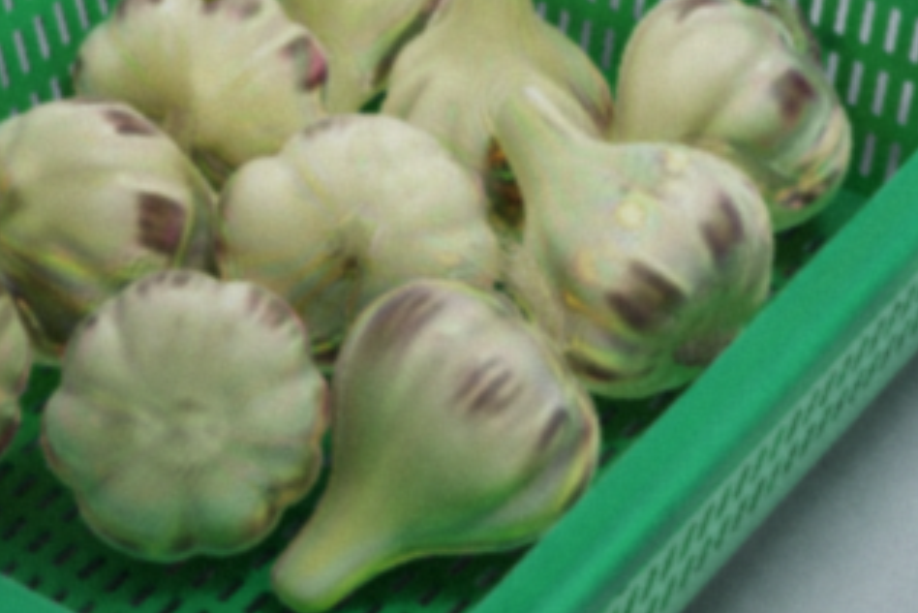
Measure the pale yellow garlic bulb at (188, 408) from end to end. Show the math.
Real size ~ 6.2 cm
Edges: (156, 560), (216, 279)
Apparent size = sqrt((216 - 156)**2 + (560 - 279)**2) = 287 px
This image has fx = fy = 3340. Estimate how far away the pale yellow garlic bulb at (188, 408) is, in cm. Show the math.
Distance = focal length * real size / apparent size = 3340 * 6.2 / 287 = 72.2 cm
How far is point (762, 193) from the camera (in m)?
0.804
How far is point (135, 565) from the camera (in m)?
0.742
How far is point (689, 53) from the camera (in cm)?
80.2
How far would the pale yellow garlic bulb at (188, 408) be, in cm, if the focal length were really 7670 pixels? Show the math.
Distance = focal length * real size / apparent size = 7670 * 6.2 / 287 = 165.7 cm
